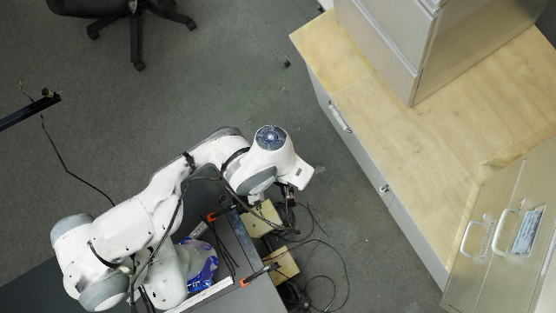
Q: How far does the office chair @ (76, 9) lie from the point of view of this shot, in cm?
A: 234 centimeters
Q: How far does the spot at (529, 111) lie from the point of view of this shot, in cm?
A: 146 centimeters
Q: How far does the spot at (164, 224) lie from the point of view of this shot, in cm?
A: 101 centimeters
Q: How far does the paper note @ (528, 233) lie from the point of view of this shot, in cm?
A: 80 centimeters
